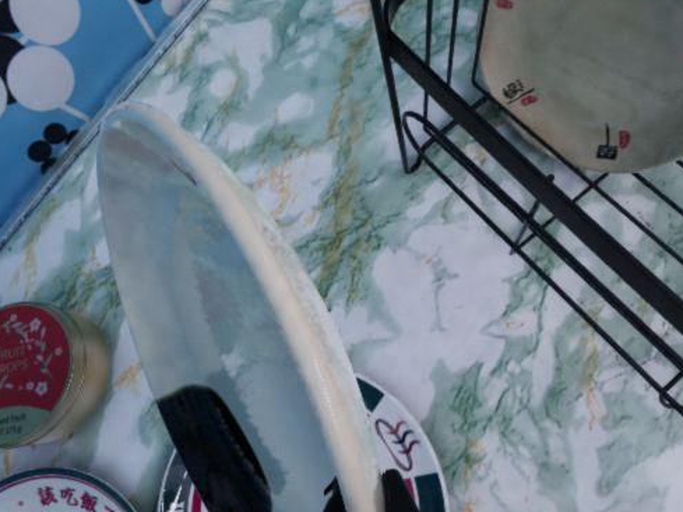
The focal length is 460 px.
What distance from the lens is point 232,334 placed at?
0.136 metres

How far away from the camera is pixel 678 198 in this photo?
0.318 meters

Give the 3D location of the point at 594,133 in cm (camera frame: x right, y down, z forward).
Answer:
(17.0, -8.3, 30.8)

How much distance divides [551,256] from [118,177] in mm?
280

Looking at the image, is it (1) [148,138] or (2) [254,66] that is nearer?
(1) [148,138]

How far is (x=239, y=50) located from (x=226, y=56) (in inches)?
0.49

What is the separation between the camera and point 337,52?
1.307ft

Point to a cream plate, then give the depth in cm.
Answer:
(169, 218), 14.8 cm

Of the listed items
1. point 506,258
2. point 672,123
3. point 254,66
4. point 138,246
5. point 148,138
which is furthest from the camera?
point 254,66

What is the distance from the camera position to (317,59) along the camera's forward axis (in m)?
0.399

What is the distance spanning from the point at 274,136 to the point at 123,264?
0.770 feet

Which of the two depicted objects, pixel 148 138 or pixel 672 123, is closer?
pixel 148 138

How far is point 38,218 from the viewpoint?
395 millimetres

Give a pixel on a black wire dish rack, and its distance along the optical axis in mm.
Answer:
(518, 163), 181 mm

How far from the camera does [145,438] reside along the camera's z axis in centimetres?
32.6

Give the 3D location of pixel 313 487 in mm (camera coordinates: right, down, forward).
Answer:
(-7, 62, 122)

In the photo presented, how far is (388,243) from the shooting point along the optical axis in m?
0.341

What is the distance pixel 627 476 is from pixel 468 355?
114 millimetres

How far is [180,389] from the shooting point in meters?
0.186
